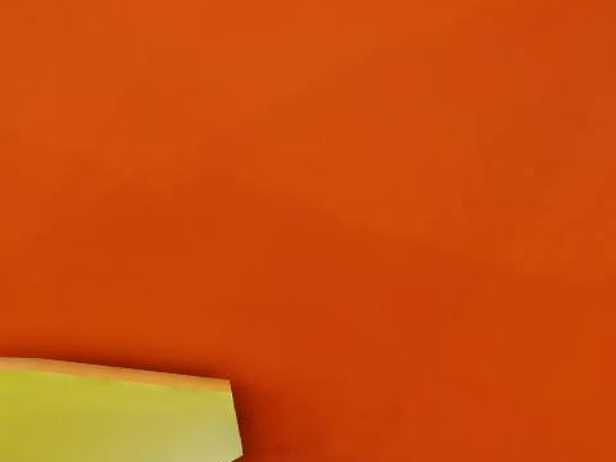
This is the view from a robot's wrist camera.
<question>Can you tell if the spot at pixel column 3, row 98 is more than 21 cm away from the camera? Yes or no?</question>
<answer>No.</answer>
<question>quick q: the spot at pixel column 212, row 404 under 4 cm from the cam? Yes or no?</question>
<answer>No.</answer>
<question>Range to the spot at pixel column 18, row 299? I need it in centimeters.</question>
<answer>About 10 cm.</answer>
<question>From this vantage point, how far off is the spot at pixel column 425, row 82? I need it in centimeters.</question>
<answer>About 10 cm.</answer>
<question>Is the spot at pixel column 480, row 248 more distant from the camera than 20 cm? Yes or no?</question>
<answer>No.</answer>
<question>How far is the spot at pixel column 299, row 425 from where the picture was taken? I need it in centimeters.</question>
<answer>About 10 cm.</answer>
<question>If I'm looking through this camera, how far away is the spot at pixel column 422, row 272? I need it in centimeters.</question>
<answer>About 10 cm.</answer>
